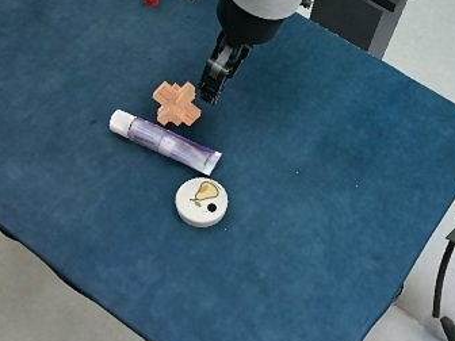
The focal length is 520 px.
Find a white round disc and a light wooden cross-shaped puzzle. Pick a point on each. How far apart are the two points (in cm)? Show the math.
White round disc: pixel (205, 203), depth ≈ 71.1 cm
Light wooden cross-shaped puzzle: pixel (168, 96), depth ≈ 74.8 cm
Difference across the image ≈ 16.7 cm
Depth difference = 74.8 - 71.1 = 3.7 cm
Distance = √(difference across the image² + depth difference²) = √(16.7² + 3.7²) = 17.1 cm
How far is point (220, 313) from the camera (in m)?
0.662
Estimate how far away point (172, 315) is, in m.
0.656
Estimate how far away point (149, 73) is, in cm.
83.3
